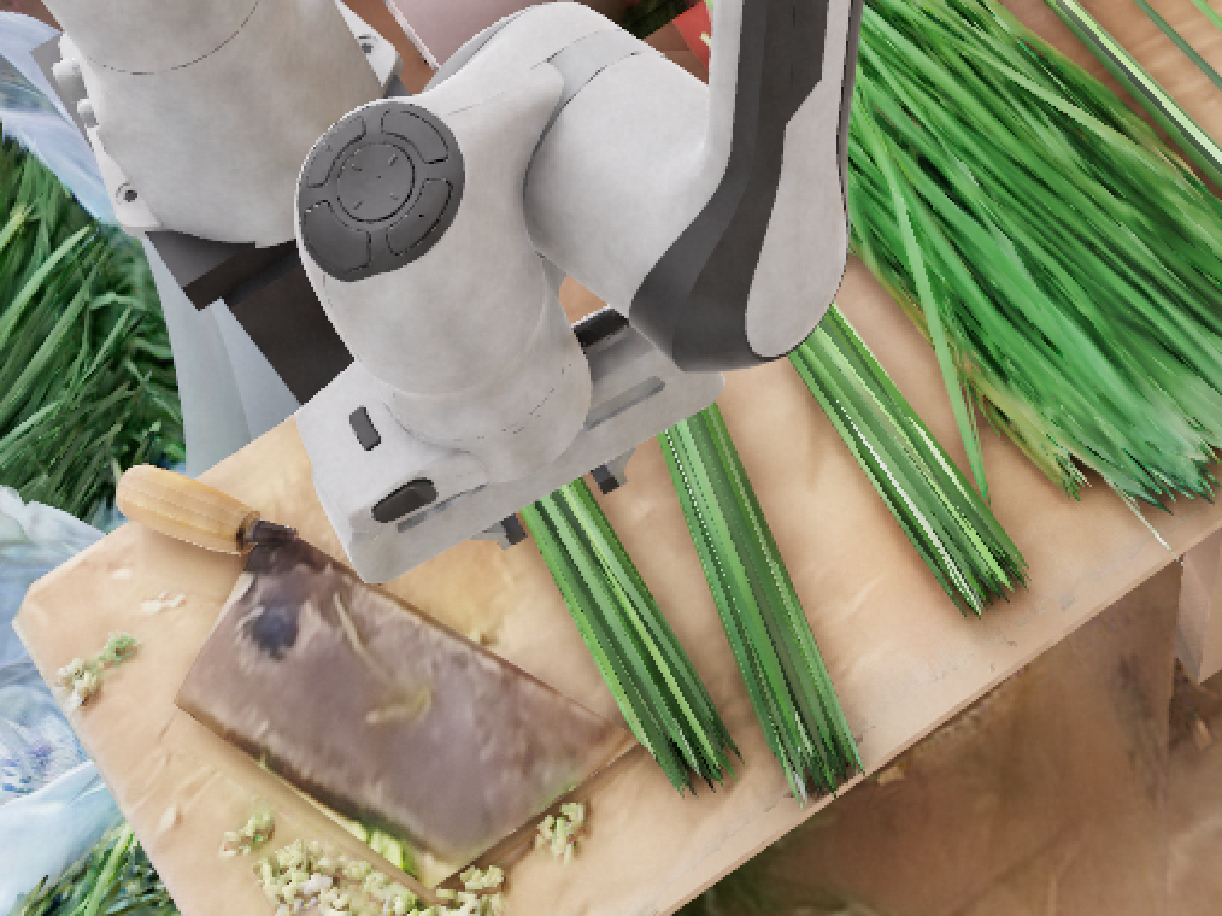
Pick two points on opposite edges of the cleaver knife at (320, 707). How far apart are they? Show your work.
True size ≈ 11.4 cm
Edge pixels: (277, 778), (390, 593)
Size in pixels = √((390 − 277)² + (778 − 593)²) = 217 px
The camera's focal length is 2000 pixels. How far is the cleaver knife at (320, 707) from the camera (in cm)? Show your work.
Distance = focal length × true size ÷ size in pixels = 2000 × 11.4 ÷ 217 = 105.1 cm
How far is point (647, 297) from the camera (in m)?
0.785
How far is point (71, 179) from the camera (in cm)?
149.5
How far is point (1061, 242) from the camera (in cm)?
105.8
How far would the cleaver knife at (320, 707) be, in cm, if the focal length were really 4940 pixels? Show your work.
Distance = focal length × true size ÷ size in pixels = 4940 × 11.4 ÷ 217 = 259.5 cm
